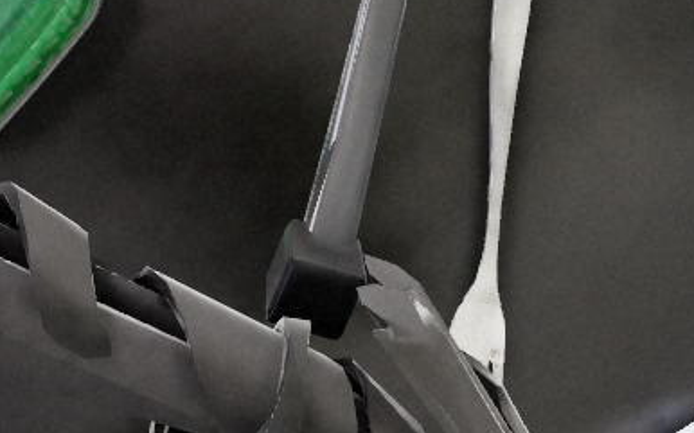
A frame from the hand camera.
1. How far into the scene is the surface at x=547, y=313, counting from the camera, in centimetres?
Its depth is about 30.8 cm.
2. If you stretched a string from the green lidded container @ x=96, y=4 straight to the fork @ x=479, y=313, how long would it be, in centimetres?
Roughly 17.1 cm.
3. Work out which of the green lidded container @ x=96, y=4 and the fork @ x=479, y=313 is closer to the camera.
Closer: the green lidded container
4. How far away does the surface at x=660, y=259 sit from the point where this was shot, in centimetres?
I'd estimate 30.7 cm.
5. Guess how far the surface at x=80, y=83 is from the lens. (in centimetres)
Roughly 28.9 cm from the viewpoint.
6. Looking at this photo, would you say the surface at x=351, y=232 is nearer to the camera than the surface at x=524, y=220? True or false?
True
